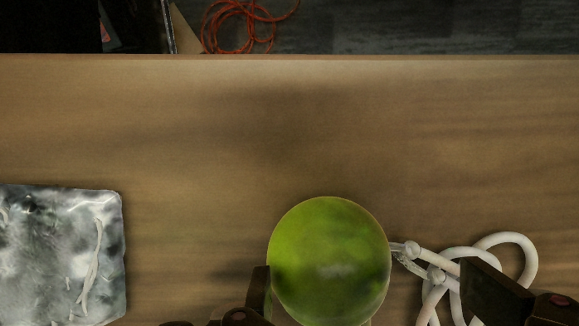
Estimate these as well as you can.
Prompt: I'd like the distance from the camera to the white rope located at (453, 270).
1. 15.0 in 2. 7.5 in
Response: 2.

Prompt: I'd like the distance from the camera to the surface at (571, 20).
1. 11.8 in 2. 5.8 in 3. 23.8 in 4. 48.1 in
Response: 4.

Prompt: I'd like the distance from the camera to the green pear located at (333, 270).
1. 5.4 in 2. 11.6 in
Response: 1.

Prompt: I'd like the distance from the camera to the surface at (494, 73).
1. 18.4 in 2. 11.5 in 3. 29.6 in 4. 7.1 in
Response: 4.

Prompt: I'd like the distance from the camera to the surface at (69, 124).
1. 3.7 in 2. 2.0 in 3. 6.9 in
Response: 3.

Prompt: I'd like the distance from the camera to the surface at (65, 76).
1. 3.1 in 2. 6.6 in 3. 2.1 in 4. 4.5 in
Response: 2.

